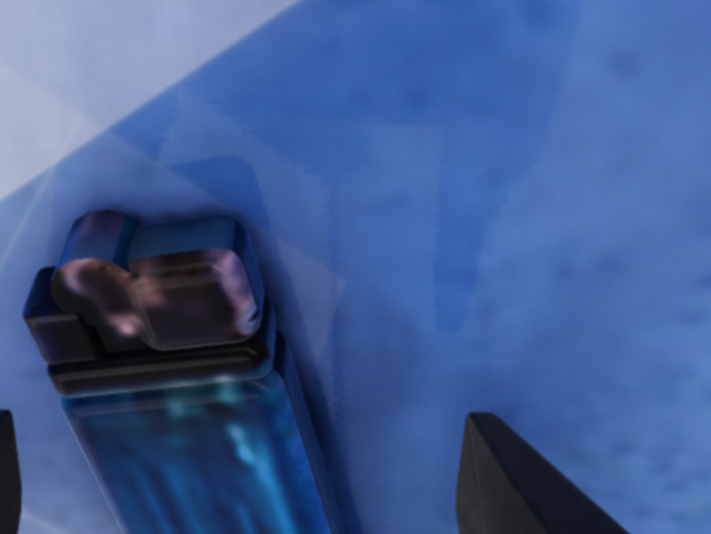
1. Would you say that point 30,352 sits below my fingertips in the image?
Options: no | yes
no
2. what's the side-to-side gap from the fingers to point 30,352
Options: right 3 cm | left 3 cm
left 3 cm
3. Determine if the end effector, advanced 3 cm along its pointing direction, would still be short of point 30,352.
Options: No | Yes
No
